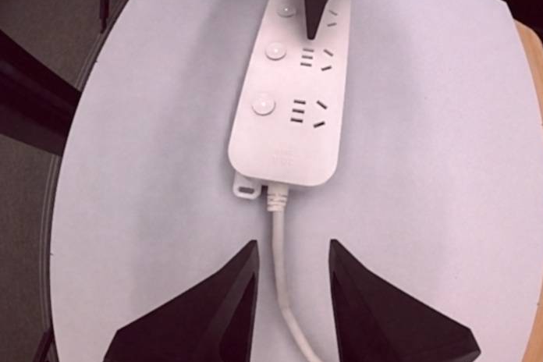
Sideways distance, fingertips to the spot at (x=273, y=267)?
1.5 centimeters left

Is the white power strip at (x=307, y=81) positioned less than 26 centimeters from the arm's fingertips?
Yep

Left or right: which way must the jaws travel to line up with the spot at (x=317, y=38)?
Right

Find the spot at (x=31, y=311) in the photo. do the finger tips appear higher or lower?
Higher

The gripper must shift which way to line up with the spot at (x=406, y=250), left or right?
Right

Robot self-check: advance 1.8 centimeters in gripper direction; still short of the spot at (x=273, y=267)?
Yep

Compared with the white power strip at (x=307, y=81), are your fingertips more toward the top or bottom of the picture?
Bottom

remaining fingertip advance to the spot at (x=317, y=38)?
10.7 centimeters

